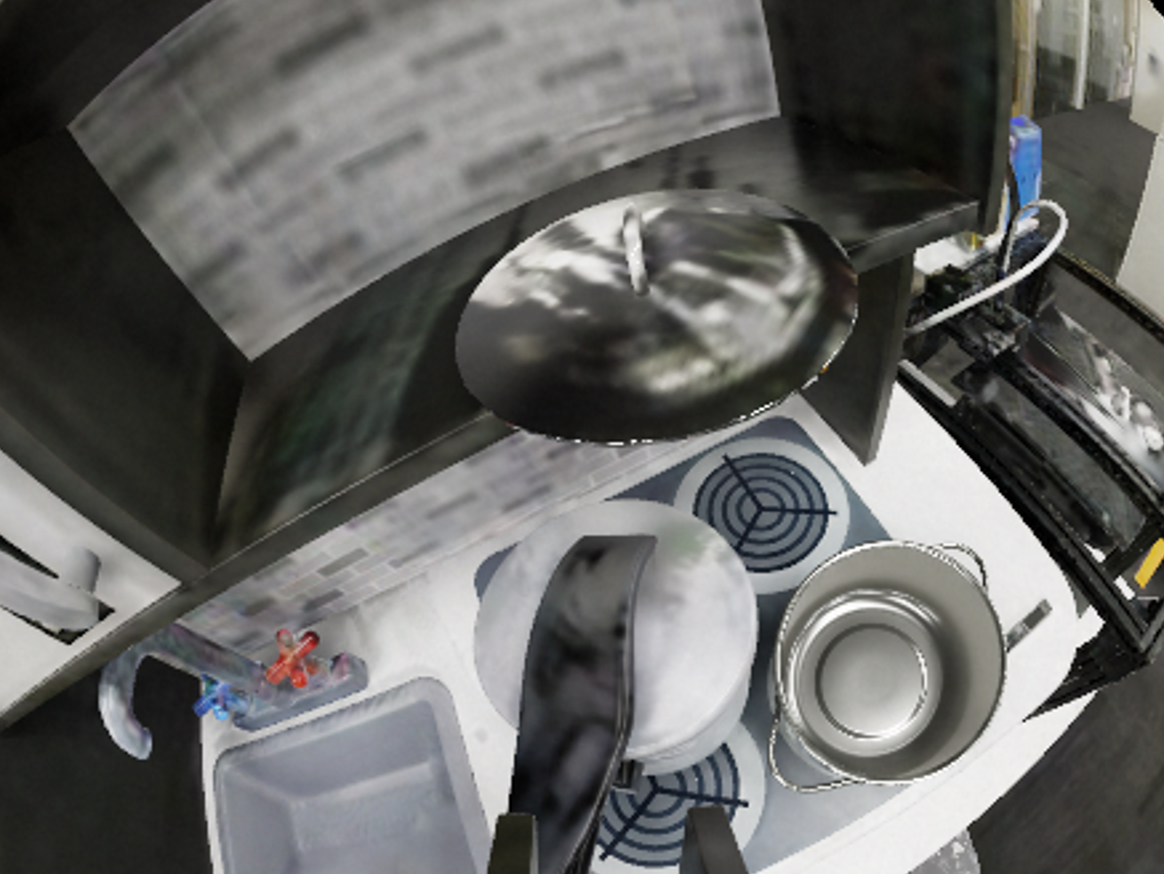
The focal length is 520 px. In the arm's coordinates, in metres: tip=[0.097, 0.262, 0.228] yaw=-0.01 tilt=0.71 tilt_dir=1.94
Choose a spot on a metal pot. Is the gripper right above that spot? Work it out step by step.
Metal pot: pixel (901, 670)
Going straight down, the gripper lands at: (691, 814)
Error right in the picture ≈ 0.125 m
Error up in the picture ≈ 0.062 m
Picture right, in the arm's axes = (cos(yaw), sin(yaw)) = (cos(-0.01), sin(-0.01)) = (1.000, -0.010)
Picture up, in the arm's axes = (-sin(yaw), cos(yaw)) = (0.010, 1.000)
Move = error right × picture right + error up × picture up = 0.125 × (1.000, -0.010) + 0.062 × (0.010, 1.000) = (0.126, 0.061) m
Goal = tip + move = (0.097, 0.262) + (0.126, 0.061) = (0.223, 0.323) m
Length of the move = √(0.126² + 0.061²) = 0.140 m
Lined up (within 0.02 m)? 0.140 ≥ 0.02, so no
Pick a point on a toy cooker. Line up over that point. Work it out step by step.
Toy cooker: pixel (643, 638)
Going straight down, the gripper lands at: (691, 814)
Error right in the picture ≈ -0.007 m
Error up in the picture ≈ 0.075 m
Picture right, in the arm's axes = (cos(yaw), sin(yaw)) = (cos(-0.01), sin(-0.01)) = (1.000, -0.010)
Picture up, in the arm's axes = (-sin(yaw), cos(yaw)) = (0.010, 1.000)
Move = error right × picture right + error up × picture up = -0.007 × (1.000, -0.010) + 0.075 × (0.010, 1.000) = (-0.006, 0.075) m
Goal = tip + move = (0.097, 0.262) + (-0.006, 0.075) = (0.091, 0.337) m
Length of the move = √((-0.006)² + 0.075²) = 0.075 m
Lined up to begin with (within 0.02 m)? 0.075 ≥ 0.02, so no
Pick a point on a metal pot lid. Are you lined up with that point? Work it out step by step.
Metal pot lid: pixel (672, 307)
Going straight down, the gripper lands at: (691, 814)
Error right in the picture ≈ 0.027 m (measured in the arm's xy plane; from this camera angle, the point appears left of the landing spot)
Error up in the picture ≈ 0.116 m
Picture right, in the arm's axes = (cos(yaw), sin(yaw)) = (cos(-0.01), sin(-0.01)) = (1.000, -0.010)
Picture up, in the arm's axes = (-sin(yaw), cos(yaw)) = (0.010, 1.000)
Move = error right × picture right + error up × picture up = 0.027 × (1.000, -0.010) + 0.116 × (0.010, 1.000) = (0.028, 0.116) m
Goal = tip + move = (0.097, 0.262) + (0.028, 0.116) = (0.125, 0.378) m
Length of the move = √(0.028² + 0.116²) = 0.119 m
Lined up (within 0.02 m)? 0.119 ≥ 0.02, so no
